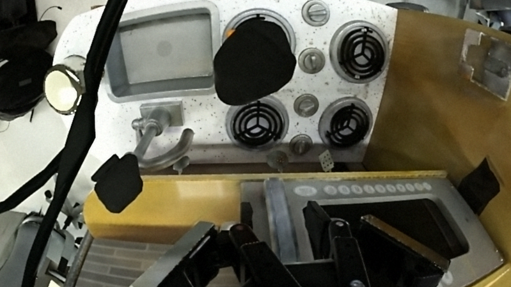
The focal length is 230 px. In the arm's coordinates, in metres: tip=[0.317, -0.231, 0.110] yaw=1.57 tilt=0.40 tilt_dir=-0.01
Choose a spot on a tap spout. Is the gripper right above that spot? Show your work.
Tap spout: pixel (167, 156)
Spot straight below the gripper: (274, 190)
Offset right in the picture: about -0.127 m
Offset up in the picture: about -0.041 m, after correcting for the viewing angle (in raw pixels, the point is above the landing spot)
Picture right, in the arm's axes = (cos(yaw), sin(yaw)) = (cos(1.57), sin(1.57)) = (0.001, 1.000)
Picture up, in the arm's axes = (-sin(yaw), cos(yaw)) = (-1.000, 0.001)
Move = offset right * picture right + offset up * picture up = -0.127 * (0.001, 1.000) + (-0.041) * (-1.000, 0.001) = (0.041, -0.127) m
New position = tip + move = (0.317, -0.231) + (0.041, -0.127) = (0.358, -0.358) m
Length of the move = sqrt(0.041^2 + (-0.127)^2) = 0.133 m
Lined up (within 0.02 m)? 0.133 >= 0.02, so no
